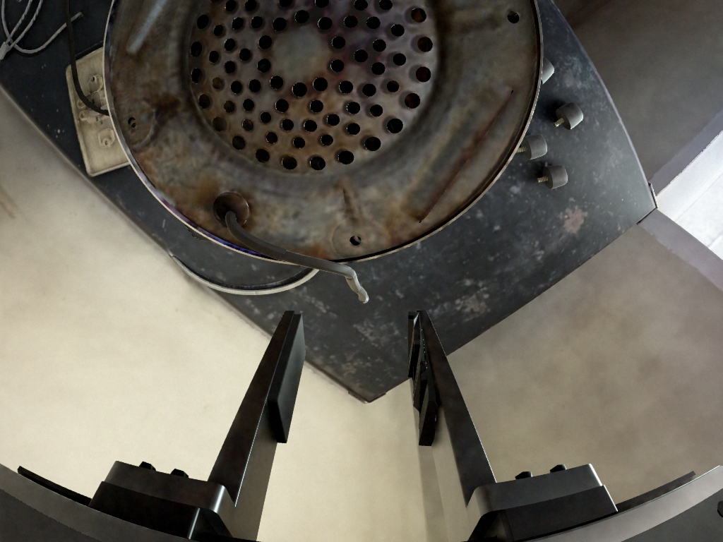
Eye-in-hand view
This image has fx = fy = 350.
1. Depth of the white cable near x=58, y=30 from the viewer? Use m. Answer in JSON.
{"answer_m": 0.198}
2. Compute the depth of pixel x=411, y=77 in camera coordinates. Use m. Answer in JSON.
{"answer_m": 0.115}
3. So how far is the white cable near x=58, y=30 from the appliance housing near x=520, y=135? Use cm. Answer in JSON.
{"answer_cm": 41.0}
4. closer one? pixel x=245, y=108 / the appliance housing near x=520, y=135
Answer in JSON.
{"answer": "appliance housing near x=520, y=135"}
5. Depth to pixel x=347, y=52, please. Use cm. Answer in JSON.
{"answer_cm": 10.6}
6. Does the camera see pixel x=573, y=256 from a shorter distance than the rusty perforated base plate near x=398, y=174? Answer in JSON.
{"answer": false}
